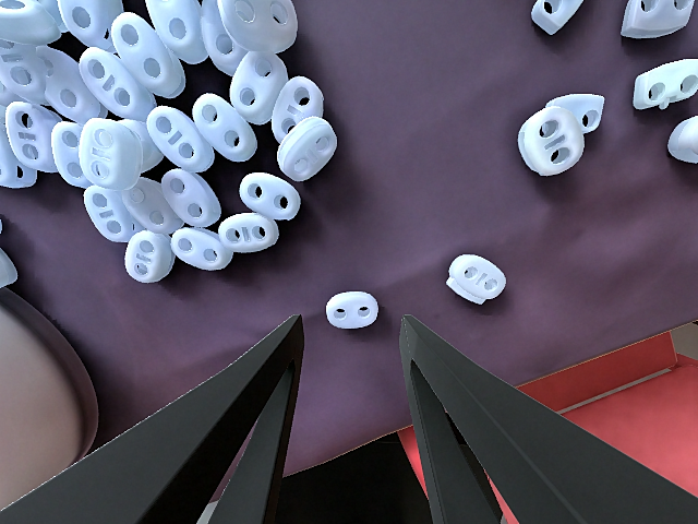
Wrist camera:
Q1. The white oval shell at (339,320) — depth?
[a] 11 mm [b] 46 mm [c] 23 mm [d] 93 mm
A1. [d]

Q2. What is the Euclidean distance between pixel (273,84) and the white cord lock shell at (185,195)?
[a] 50 mm [b] 81 mm
A2. [a]

Q3. If I'm looking through this camera, how far away is the white cord lock shell at (185,195)?
[a] 237 mm [b] 81 mm [c] 116 mm [d] 166 mm
A3. [b]

Q4. Looking at this photo, what's the depth of the white insert at (662,76)?
[a] 73 mm [b] 47 mm
A4. [a]

Q5. Give me the range from the camera to pixel (315,30).
[a] 151 mm [b] 37 mm [c] 74 mm
A5. [c]

Q6. What's the distance to pixel (273,84) from the camera position?
[a] 71 mm [b] 19 mm [c] 10 mm [d] 37 mm
A6. [a]

Q7. Give me the depth of pixel (515,215).
[a] 89 mm [b] 21 mm [c] 44 mm
A7. [a]

Q8. how far away is pixel (19,306) from the camera in this shot
[a] 15 mm [b] 28 mm [c] 52 mm [d] 96 mm
A8. [d]

